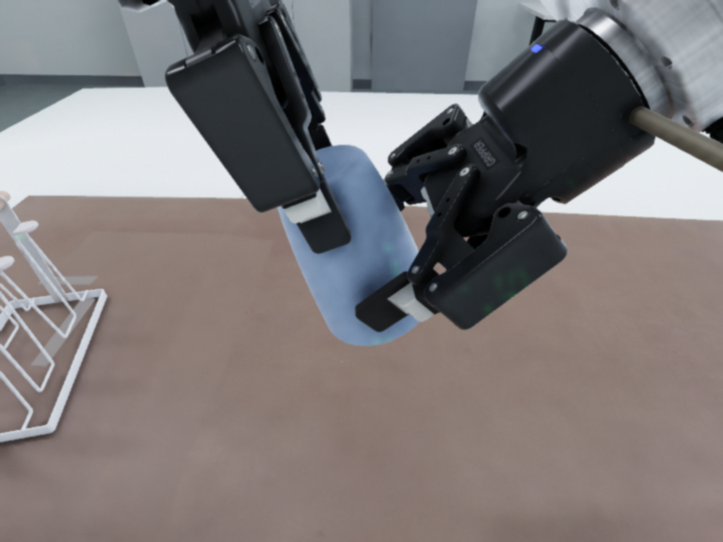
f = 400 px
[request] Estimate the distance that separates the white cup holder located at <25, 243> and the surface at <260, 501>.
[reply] 18.1 inches
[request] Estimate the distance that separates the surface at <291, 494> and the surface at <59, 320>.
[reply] 17.2 inches
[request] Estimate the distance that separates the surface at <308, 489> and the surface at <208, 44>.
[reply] 16.3 inches
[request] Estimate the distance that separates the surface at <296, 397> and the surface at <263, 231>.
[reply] 14.6 inches
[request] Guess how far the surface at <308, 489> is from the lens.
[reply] 16.4 inches
